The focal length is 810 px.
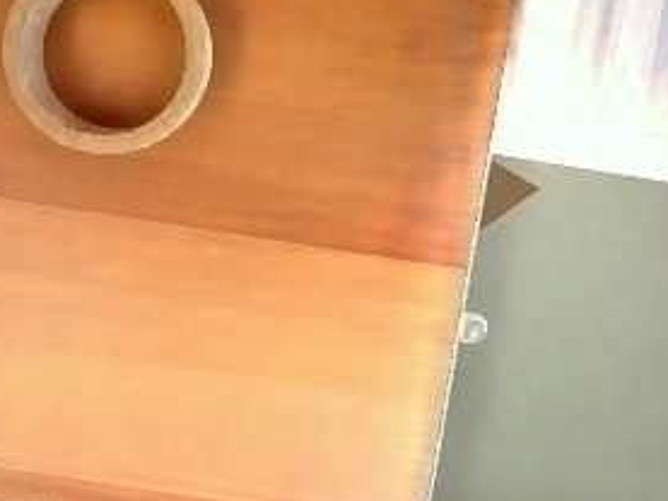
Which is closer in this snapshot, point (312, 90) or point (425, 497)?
point (312, 90)

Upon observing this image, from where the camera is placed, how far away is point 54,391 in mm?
180

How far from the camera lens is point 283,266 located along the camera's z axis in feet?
0.584

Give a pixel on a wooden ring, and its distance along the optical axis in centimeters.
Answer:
(27, 78), 15.1 centimeters

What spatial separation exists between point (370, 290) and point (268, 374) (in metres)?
0.029

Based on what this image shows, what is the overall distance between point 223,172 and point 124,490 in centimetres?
7.5

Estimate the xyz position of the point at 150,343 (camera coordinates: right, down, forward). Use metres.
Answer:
(-0.041, 0.020, 0.180)

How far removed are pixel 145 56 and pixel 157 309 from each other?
5.5 centimetres

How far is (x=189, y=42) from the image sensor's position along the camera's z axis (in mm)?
151

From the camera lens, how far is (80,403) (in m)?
0.181

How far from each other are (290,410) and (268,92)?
0.231 ft

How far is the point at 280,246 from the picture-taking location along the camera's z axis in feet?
0.581

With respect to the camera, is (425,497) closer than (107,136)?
No

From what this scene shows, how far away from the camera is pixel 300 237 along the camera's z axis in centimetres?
17.7

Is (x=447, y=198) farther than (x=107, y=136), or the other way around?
(x=447, y=198)

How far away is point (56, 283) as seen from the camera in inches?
6.88

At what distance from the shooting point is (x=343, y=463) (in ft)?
0.621

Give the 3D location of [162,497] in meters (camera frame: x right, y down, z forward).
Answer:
(-0.039, 0.054, 0.188)
